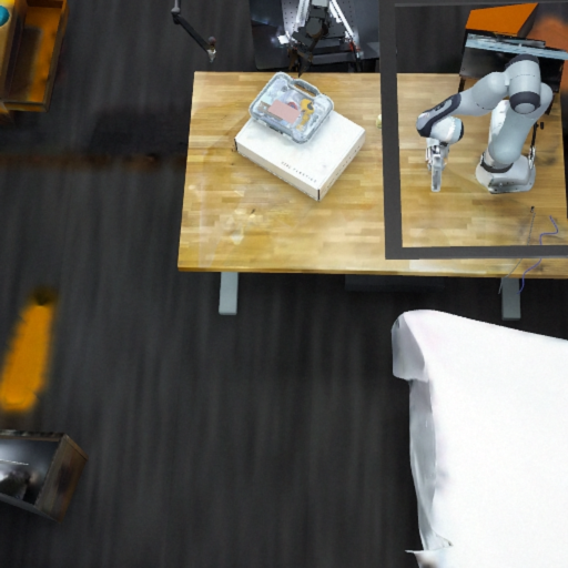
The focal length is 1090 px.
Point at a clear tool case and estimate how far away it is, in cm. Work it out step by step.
Pixel: (302, 119)
Edge pixels: (264, 87), (318, 128)
Size in pixels = √((318 − 264)² + (128 − 87)²) = 68 px
True size ≈ 28.1 cm
Depth = focal length × true size / size in pixels = 1090 × 28.1 / 68 = 450.4 cm
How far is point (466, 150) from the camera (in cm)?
444.3
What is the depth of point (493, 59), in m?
4.368
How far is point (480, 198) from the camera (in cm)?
436.0
